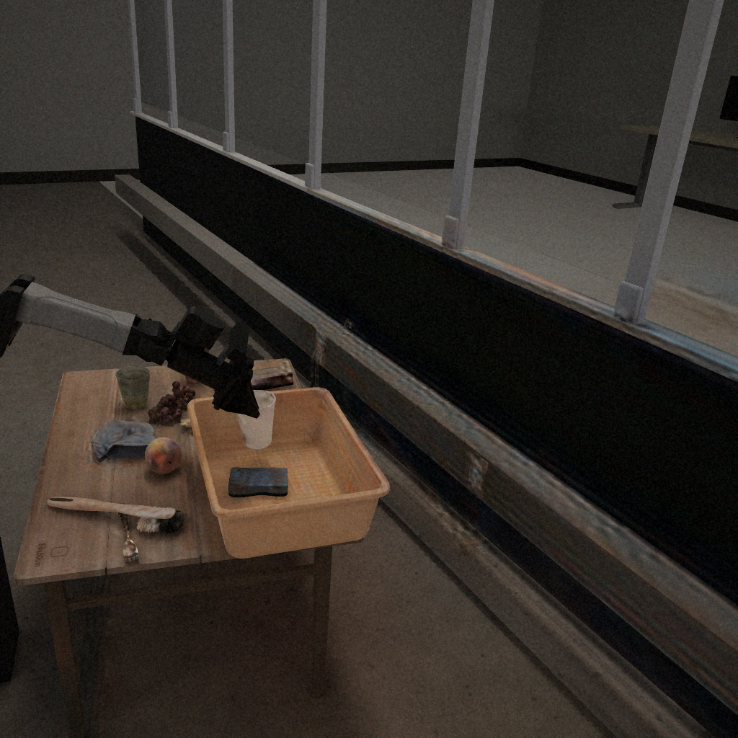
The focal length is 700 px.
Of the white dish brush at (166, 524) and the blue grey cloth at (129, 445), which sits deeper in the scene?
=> blue grey cloth
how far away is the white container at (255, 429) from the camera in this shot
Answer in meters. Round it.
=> 1.4
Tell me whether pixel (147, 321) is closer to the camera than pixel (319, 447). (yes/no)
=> yes
